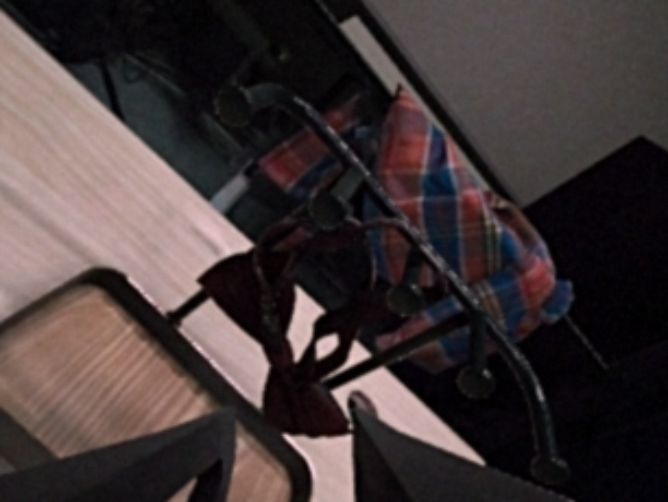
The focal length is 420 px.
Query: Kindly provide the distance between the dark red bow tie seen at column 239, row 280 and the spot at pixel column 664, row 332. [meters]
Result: 1.677
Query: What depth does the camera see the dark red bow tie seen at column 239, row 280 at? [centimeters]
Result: 21.1
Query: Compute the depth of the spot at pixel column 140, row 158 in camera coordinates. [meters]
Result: 0.374
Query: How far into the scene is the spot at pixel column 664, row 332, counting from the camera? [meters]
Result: 1.412
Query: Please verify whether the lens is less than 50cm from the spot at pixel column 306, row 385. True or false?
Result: true
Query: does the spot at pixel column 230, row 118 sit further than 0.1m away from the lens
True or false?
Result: true
